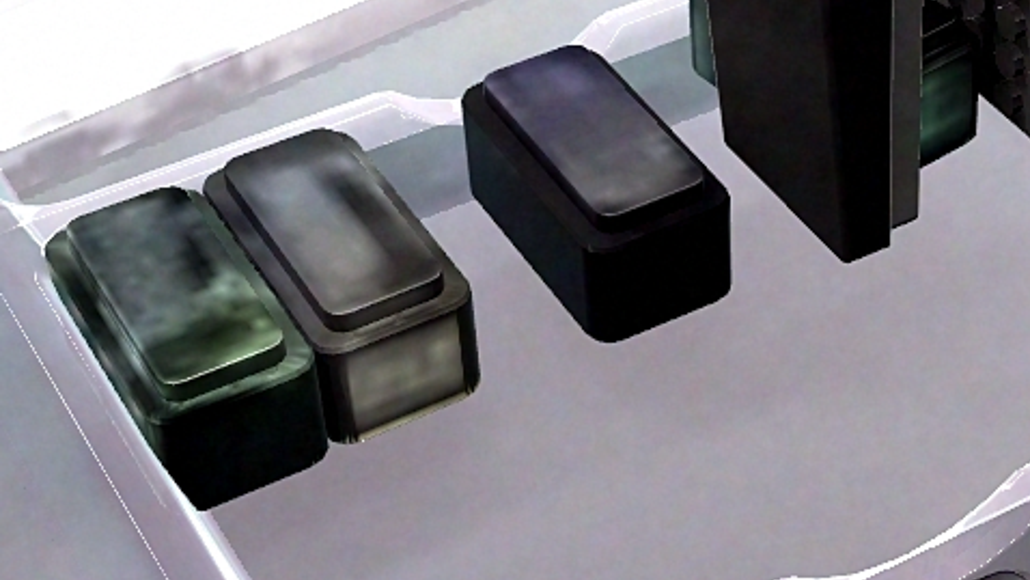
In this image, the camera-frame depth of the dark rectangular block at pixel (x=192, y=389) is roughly 20.3 centimetres.
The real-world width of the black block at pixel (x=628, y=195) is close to 1.8 centimetres.
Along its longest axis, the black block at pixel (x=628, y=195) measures 2.9 centimetres.
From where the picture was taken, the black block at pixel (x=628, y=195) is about 22.0 centimetres away.
